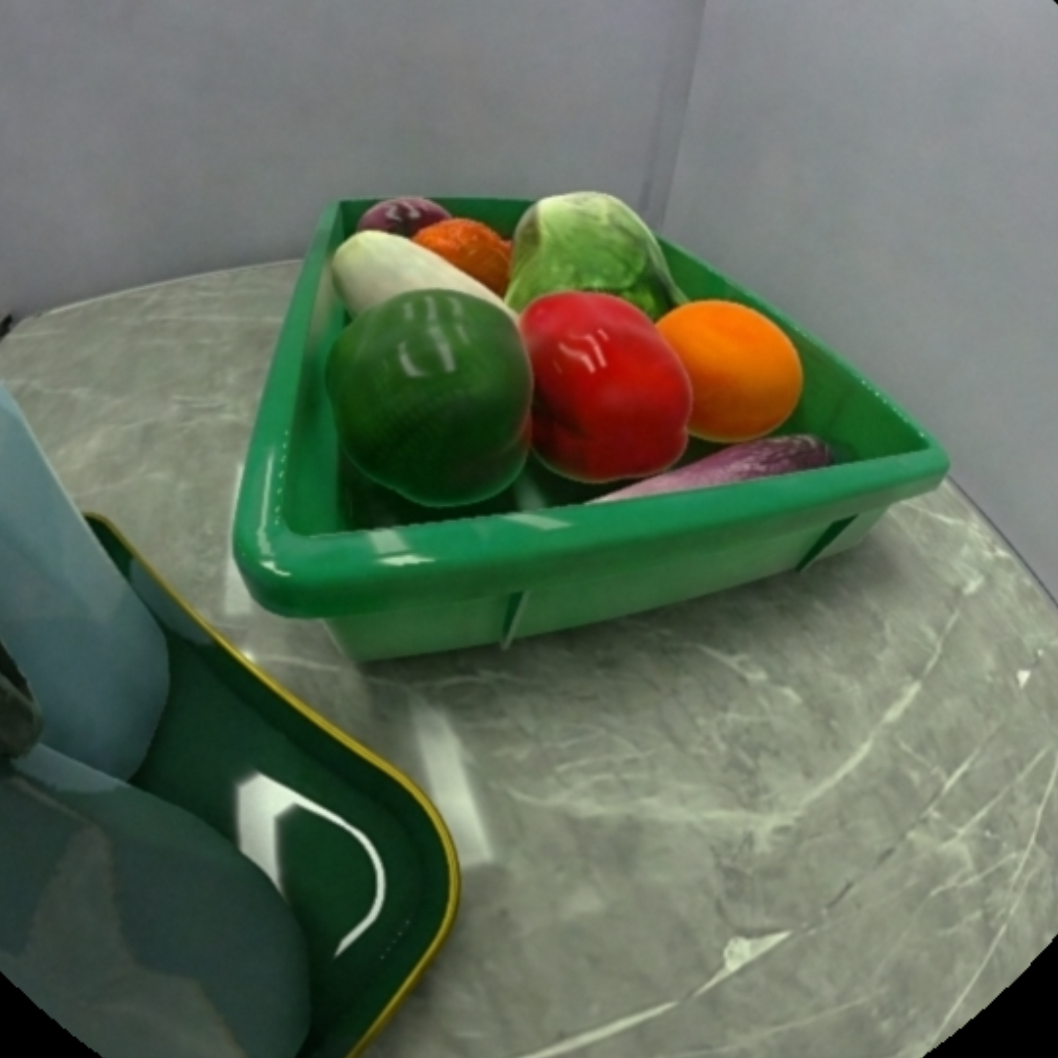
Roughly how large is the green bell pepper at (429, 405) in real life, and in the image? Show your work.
Physical span: about 7.3 cm
Endpoints: (429, 287), (429, 506)
Span in the image = 506 - 287 = 219 px
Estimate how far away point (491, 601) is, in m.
0.124
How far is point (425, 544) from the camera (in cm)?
9.3
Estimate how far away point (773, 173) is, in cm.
34.7
